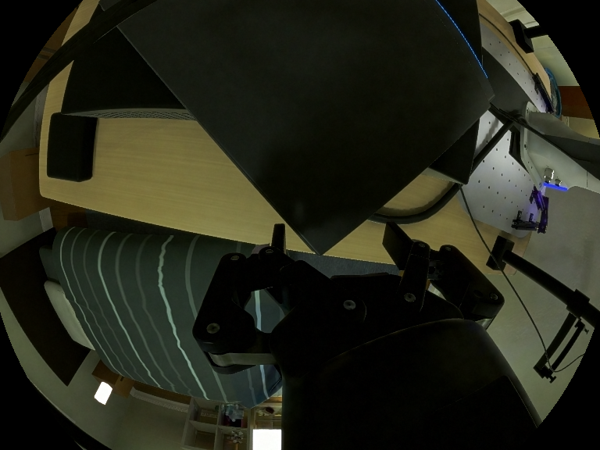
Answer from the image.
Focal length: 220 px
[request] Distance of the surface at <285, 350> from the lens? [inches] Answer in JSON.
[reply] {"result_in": 2.5}
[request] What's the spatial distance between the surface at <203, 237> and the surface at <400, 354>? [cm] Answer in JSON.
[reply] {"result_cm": 107.1}
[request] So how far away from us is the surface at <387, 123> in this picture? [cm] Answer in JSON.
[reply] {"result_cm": 13.1}
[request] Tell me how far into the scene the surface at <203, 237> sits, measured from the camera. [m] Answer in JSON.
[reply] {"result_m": 0.985}
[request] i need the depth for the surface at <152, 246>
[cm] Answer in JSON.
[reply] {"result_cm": 90.5}
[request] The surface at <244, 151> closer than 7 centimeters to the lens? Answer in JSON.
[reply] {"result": false}
